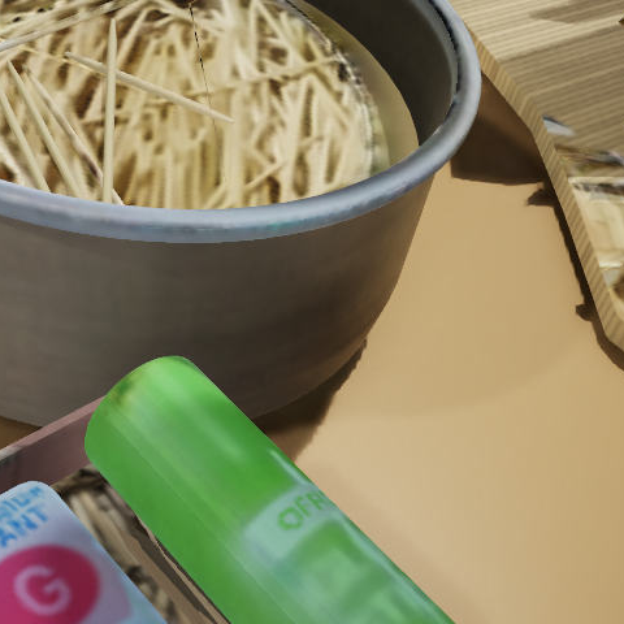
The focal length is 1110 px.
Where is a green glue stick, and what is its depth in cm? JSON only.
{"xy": [263, 538], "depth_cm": 12.6}
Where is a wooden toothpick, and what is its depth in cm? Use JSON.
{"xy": [1, 102], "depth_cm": 19.7}
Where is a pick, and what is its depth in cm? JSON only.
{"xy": [117, 3], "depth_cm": 21.9}
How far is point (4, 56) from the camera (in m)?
0.210
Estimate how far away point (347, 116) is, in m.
0.205
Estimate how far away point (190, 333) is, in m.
0.159
